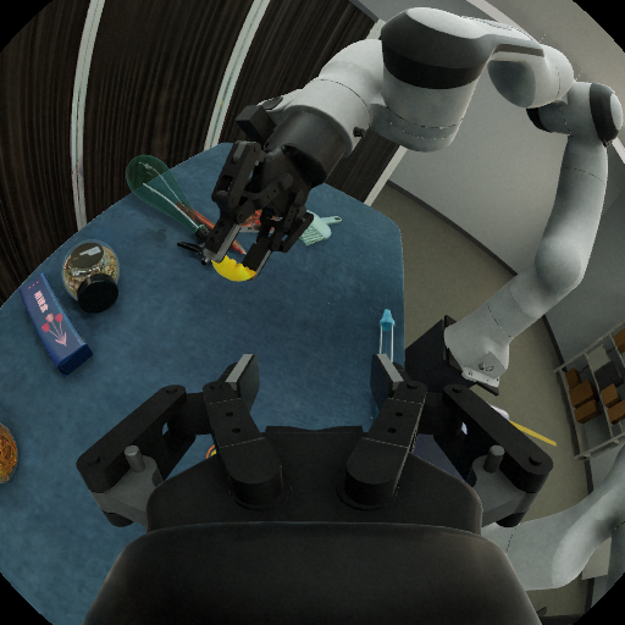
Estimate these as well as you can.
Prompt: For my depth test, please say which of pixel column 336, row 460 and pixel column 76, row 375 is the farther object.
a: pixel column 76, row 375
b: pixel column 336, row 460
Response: a

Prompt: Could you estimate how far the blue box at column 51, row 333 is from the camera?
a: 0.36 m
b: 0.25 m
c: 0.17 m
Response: b

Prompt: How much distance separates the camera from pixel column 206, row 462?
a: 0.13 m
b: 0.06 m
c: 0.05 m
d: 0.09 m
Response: b

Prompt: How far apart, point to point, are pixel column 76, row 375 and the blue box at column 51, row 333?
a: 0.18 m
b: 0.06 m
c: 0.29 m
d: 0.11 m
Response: b

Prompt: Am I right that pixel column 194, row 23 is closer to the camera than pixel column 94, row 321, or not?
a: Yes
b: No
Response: b

